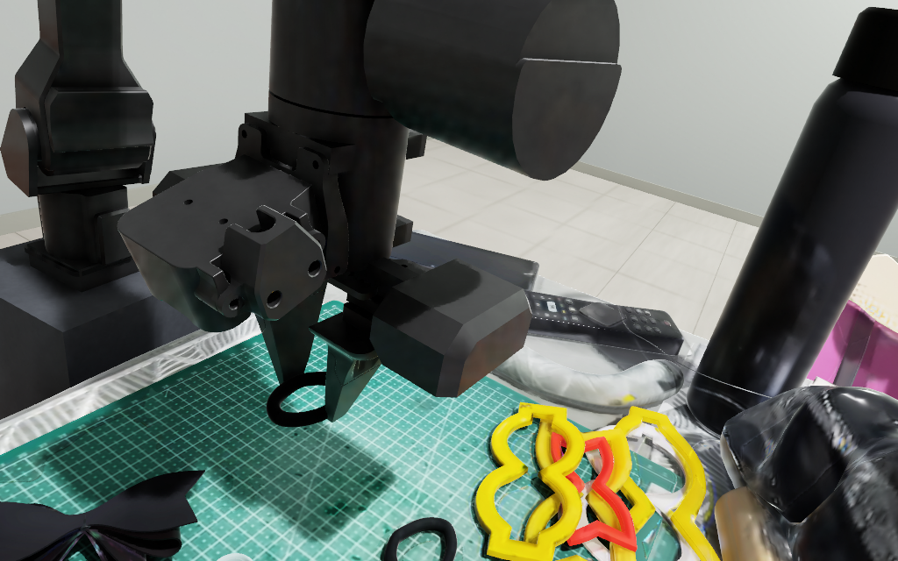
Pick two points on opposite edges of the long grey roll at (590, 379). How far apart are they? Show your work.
Physical size ≈ 13.7 cm
Opposite edges: (498, 370), (680, 389)
Apparent size = √((680 - 498)² + (389 - 370)²) = 183 px
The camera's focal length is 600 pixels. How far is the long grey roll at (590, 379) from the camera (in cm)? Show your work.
Distance from the camera = focal length × physical size / apparent size = 600 × 13.7 / 183 = 44.9 cm
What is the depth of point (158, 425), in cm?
34.5
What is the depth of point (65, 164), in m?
0.409
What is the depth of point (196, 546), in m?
0.282
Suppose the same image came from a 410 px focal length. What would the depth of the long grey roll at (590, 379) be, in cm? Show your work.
Distance from the camera = focal length × physical size / apparent size = 410 × 13.7 / 183 = 30.7 cm
